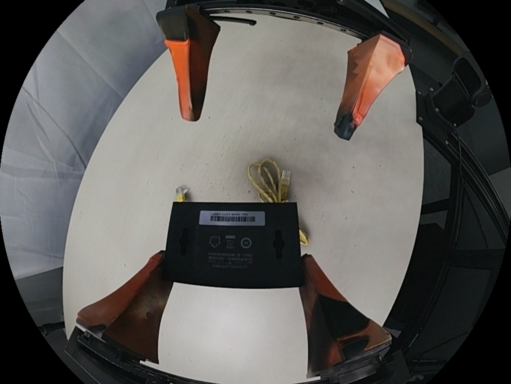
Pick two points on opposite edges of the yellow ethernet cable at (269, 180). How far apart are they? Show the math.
Real size ≈ 5.4 cm
Opposite edges: (269, 159), (269, 200)
Size in the image = 200 - 159 = 41 px
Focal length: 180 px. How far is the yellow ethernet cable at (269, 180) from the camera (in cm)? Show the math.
Depth = focal length × real size / size in the image = 180 × 5.4 / 41 = 23.7 cm
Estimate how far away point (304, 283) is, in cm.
8.9
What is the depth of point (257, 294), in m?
0.214
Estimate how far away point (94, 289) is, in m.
0.227
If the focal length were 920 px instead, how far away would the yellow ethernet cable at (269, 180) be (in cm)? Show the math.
Depth = focal length × real size / size in the image = 920 × 5.4 / 41 = 121.2 cm
